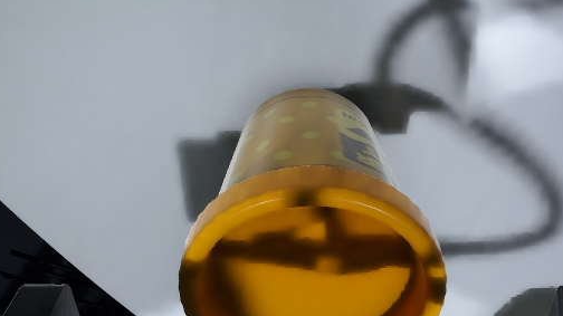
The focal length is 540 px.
The left-right offset of pixel (282, 101) with respect to the end effector is 0.6 centimeters to the left.
The straight-line distance between the gripper tips and pixel (275, 112) is 4.3 centimeters.
In the gripper's forward direction, the gap from the tips to pixel (282, 101) measures 4.5 centimeters.
The range from the camera to pixel (345, 118) is 12.7 centimeters.
The off-center distance of pixel (345, 118) from the gripper centerline is 0.9 centimeters to the right.
